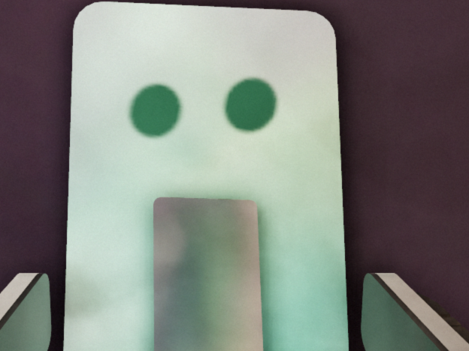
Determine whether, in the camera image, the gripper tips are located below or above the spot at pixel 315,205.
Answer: Below.
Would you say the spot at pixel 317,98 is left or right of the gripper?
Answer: Right.
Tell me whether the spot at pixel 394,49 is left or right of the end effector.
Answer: Right.
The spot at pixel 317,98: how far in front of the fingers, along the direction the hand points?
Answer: Approximately 1.6 cm.
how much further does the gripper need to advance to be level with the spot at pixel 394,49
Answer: Approximately 3.3 cm.
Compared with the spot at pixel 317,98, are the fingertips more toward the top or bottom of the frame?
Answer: Bottom.
